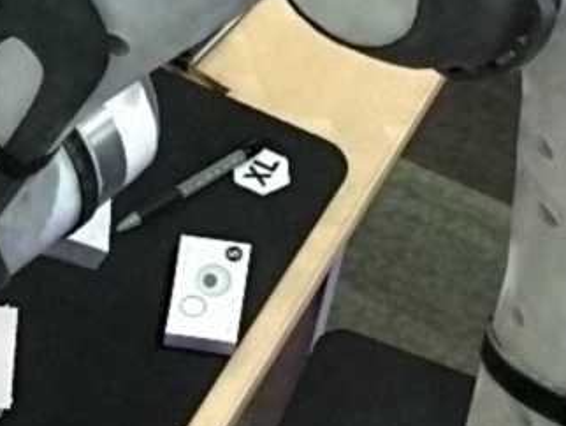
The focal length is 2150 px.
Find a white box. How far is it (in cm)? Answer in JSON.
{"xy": [217, 270], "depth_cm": 149.0}
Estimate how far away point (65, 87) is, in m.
0.95
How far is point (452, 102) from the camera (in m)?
2.64
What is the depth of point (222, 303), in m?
1.47
